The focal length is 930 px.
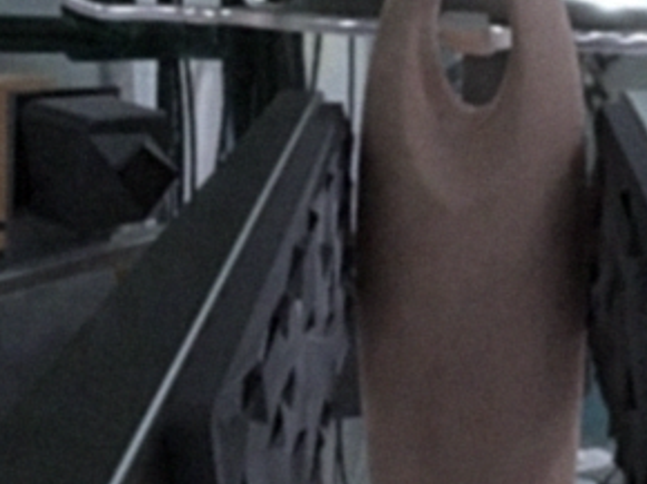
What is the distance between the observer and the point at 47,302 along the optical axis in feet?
0.555

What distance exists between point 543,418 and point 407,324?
16 mm

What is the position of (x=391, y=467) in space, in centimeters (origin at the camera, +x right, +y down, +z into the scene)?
(0.7, 2.3, 9.2)

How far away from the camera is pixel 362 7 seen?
0.118 m

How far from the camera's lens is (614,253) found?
7.3 centimetres

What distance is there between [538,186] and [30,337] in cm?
11.2

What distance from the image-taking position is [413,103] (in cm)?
8.0

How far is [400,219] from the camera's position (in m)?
0.082

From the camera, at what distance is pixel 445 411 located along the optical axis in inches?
3.42

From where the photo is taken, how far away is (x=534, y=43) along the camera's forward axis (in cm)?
7.6

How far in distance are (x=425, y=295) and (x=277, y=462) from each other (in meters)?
0.032

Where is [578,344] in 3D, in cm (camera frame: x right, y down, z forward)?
(2.5, 1.0, 8.7)

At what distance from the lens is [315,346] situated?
0.226 feet

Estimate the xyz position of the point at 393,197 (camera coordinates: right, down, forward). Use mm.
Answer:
(6, -4, 82)

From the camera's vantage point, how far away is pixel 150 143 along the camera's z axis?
0.627ft
